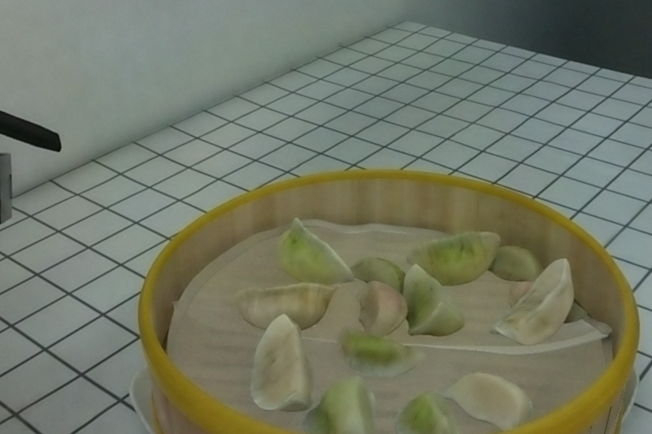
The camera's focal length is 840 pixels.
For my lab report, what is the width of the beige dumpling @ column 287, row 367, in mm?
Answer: 30 millimeters.
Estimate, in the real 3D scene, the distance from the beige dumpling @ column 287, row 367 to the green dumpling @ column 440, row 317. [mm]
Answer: 89 millimeters.
